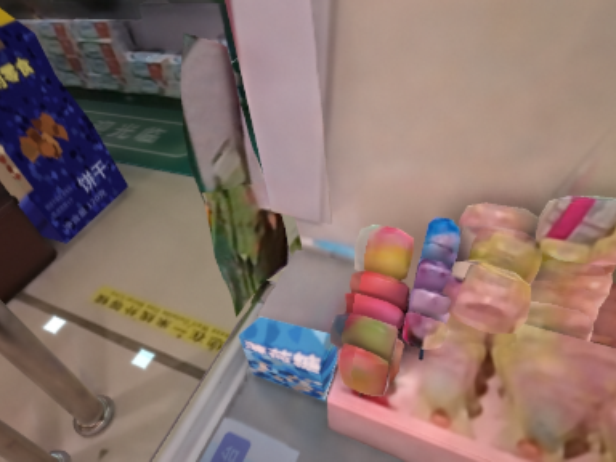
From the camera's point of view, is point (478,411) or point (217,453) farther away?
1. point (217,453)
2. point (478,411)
1. point (217,453)
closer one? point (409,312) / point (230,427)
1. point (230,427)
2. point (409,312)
2. point (409,312)
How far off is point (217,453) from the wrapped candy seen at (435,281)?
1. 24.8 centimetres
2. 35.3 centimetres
1. 24.8 centimetres
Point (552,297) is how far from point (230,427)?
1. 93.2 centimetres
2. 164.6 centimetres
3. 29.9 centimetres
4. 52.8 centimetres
3. 29.9 centimetres
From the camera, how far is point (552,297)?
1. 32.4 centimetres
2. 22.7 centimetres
1. 32.4 centimetres
